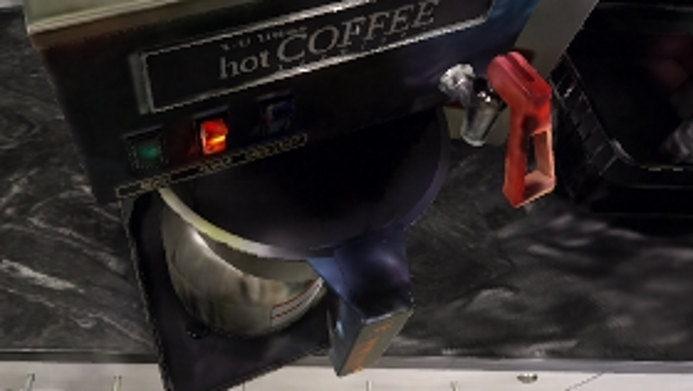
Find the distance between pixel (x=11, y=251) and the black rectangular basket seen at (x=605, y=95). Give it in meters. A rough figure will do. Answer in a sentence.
distance from pixel (x=11, y=251) to the black rectangular basket seen at (x=605, y=95) is roughly 0.81 m
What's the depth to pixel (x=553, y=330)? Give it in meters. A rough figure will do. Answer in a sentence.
The estimated depth of pixel (x=553, y=330) from the camera is 0.62 m.
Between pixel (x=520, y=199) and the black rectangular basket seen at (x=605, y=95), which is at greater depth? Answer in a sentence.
As for pixel (x=520, y=199) and the black rectangular basket seen at (x=605, y=95), the farther away is the black rectangular basket seen at (x=605, y=95).
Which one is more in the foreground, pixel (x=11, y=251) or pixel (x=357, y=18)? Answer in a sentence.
In the depth comparison of pixel (x=11, y=251) and pixel (x=357, y=18), the closer one is pixel (x=357, y=18).
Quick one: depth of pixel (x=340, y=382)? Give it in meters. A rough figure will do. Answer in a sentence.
The distance between the lens and pixel (x=340, y=382) is 0.68 m.
